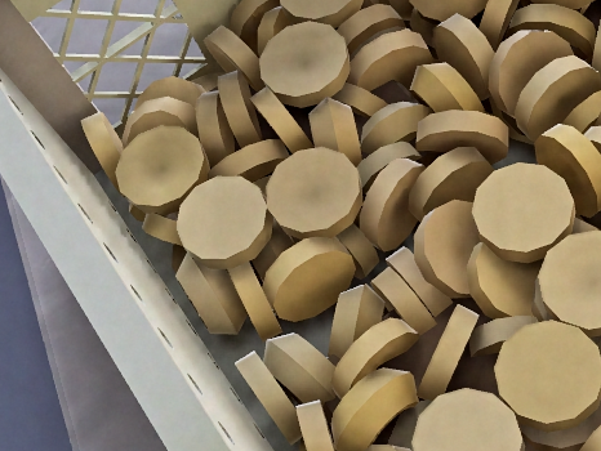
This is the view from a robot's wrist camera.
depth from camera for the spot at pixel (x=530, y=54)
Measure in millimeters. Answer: 437 mm
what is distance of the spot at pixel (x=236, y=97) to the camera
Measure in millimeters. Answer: 456 mm
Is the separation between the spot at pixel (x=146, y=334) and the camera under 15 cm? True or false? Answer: False
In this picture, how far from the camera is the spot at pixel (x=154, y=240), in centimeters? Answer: 49.6 cm
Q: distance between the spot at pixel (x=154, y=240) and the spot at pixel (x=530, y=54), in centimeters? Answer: 18.6 cm
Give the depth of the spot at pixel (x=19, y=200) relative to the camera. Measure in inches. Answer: 14.2 in
